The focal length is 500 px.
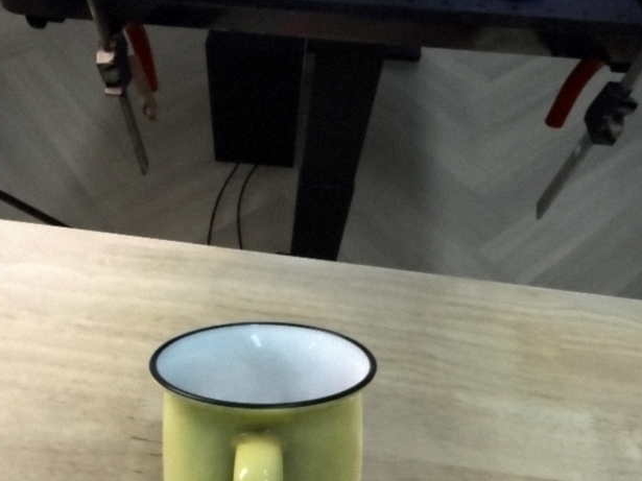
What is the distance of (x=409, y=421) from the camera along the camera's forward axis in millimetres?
314

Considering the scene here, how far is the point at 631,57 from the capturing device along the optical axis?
0.51 meters

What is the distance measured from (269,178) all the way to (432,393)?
1109mm

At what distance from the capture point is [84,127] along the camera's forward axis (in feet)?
4.67

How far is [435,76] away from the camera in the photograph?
5.716 feet

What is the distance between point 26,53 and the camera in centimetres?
160.1

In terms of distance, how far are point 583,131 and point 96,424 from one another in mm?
1682

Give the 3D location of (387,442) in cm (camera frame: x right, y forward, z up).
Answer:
(3.8, 30.4, -12.6)

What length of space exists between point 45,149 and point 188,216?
1.594 feet

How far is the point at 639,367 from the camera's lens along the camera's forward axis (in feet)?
1.18

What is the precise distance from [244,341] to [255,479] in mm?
108

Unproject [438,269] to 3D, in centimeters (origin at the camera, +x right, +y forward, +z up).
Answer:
(27.0, 126.2, -8.1)

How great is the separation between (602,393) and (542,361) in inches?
1.56

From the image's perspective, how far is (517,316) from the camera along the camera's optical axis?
1.223 ft

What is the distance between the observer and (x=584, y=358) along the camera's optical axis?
359 millimetres

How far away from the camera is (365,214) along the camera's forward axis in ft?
4.41

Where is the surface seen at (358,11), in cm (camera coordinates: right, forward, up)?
(2.7, 47.2, 19.9)
